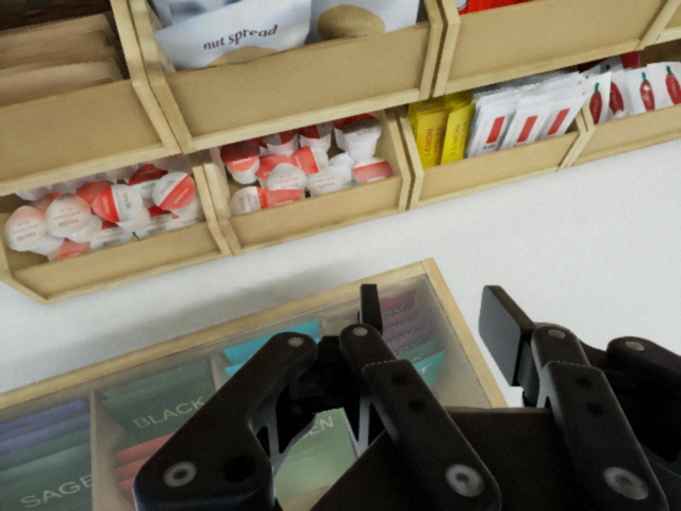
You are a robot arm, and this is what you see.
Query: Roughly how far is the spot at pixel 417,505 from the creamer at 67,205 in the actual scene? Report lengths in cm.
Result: 34.6 centimeters
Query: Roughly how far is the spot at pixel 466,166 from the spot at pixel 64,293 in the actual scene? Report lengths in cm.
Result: 36.2 centimeters
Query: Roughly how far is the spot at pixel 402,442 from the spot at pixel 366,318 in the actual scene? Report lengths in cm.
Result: 5.9 centimeters
